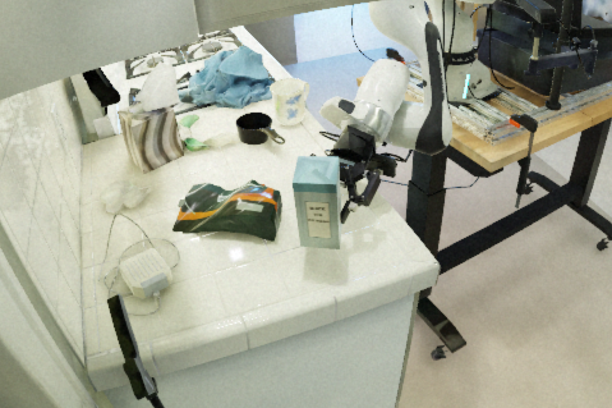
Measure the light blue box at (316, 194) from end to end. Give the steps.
Physical size ≈ 15.4 cm
Edges: (315, 156), (319, 247)
Size in pixels = √((319 - 315)² + (247 - 156)²) = 91 px
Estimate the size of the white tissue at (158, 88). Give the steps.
Physical size ≈ 10.1 cm
Edges: (144, 80), (180, 101)
Size in pixels = √((180 - 144)² + (101 - 80)²) = 42 px
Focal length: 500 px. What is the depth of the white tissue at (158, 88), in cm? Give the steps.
Distance from the camera = focal length × physical size / size in pixels = 500 × 10.1 / 42 = 120.2 cm
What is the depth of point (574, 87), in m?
1.286
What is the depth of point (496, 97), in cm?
134.9
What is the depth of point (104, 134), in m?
1.313
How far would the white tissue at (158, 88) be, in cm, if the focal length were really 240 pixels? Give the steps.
Distance from the camera = focal length × physical size / size in pixels = 240 × 10.1 / 42 = 57.7 cm
